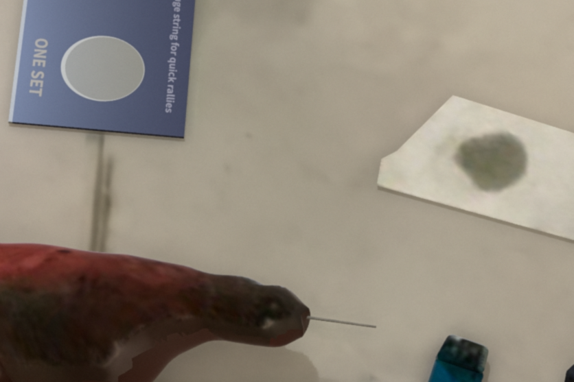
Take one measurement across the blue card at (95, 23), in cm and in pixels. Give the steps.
Real size ≈ 9.4 cm
Edge pixels: (21, 17), (192, 32)
Apparent size = √((192 − 21)² + (32 − 17)²) = 172 px
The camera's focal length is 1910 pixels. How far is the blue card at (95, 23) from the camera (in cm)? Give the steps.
Depth = focal length × real size / apparent size = 1910 × 9.4 / 172 = 104.4 cm
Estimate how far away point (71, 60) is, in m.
1.029
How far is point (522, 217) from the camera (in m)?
1.014
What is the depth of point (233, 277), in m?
0.943
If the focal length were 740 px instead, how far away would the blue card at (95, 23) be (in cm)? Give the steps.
Depth = focal length × real size / apparent size = 740 × 9.4 / 172 = 40.4 cm
